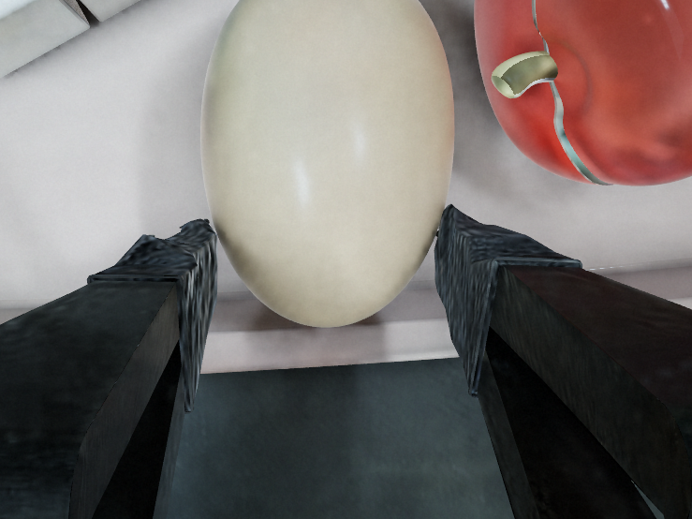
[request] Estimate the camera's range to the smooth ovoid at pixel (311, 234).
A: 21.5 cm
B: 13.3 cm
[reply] B
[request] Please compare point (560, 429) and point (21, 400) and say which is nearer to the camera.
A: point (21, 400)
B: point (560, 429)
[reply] A
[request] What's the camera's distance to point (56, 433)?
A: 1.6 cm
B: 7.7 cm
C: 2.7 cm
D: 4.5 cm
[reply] B
